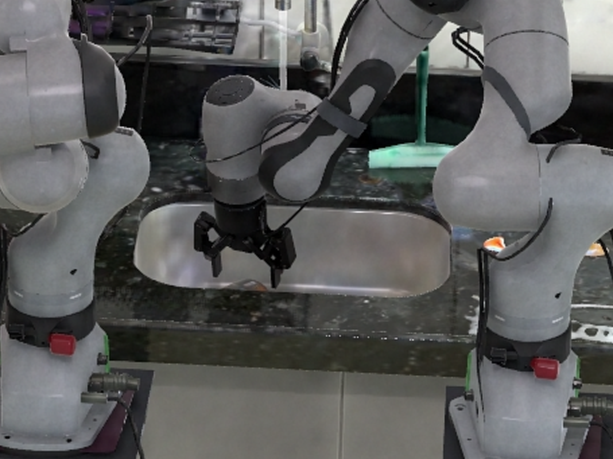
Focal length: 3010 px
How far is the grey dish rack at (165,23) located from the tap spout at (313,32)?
Approximately 0.22 m.
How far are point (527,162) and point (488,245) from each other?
Around 0.62 m.
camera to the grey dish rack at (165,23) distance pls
I'd estimate 4.50 m.
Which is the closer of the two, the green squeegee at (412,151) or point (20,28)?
Point (20,28), I think.
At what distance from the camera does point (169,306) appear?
Somewhere near 4.21 m.
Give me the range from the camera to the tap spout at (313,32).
It's roughly 4.52 m from the lens.
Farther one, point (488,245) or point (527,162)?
Point (488,245) is the more distant one.
